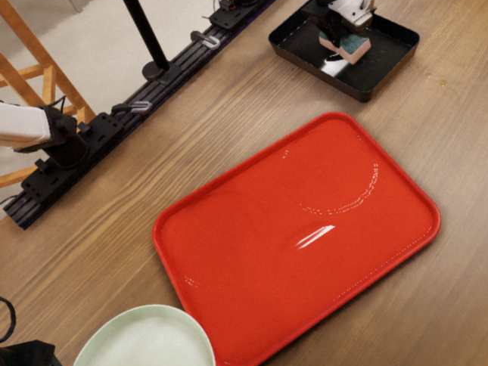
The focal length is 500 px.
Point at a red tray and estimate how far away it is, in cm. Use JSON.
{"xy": [302, 227], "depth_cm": 80.6}
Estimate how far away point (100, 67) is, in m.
2.24
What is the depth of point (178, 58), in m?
1.08
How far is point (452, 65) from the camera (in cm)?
96.9
